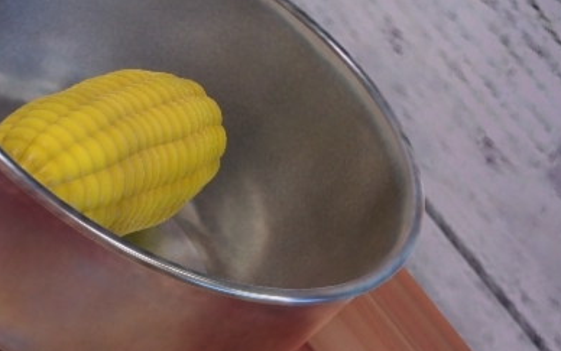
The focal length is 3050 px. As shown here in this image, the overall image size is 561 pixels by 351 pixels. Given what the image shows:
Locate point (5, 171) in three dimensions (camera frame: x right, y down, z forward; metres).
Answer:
(-0.050, -0.001, 0.549)

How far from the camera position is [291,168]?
0.648 meters

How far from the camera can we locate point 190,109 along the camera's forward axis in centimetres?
61.6

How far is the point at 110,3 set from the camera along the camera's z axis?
25.52 inches

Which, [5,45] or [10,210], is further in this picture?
[5,45]

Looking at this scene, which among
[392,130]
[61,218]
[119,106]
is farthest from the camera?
[392,130]

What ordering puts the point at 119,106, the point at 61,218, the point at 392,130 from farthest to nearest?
the point at 392,130, the point at 119,106, the point at 61,218

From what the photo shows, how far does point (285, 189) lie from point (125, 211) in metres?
0.070

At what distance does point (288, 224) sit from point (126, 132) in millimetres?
69

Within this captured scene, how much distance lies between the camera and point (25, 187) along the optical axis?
548 mm

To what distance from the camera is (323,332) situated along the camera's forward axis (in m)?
0.649

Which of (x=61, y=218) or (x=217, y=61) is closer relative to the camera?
(x=61, y=218)

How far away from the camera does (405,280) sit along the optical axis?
68.3cm

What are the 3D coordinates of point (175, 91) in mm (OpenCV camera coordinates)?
(-21, -17, 617)

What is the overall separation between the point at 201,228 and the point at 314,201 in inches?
1.04

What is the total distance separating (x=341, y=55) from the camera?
2.114ft

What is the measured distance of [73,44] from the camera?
65.1 centimetres

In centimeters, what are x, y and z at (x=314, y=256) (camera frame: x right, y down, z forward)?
(0.7, 1.7, 63.4)

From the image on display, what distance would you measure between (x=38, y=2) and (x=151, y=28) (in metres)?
0.026

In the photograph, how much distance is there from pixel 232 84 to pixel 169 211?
0.046 m

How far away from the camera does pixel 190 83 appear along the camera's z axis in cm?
63.4

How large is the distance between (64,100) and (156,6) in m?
0.071
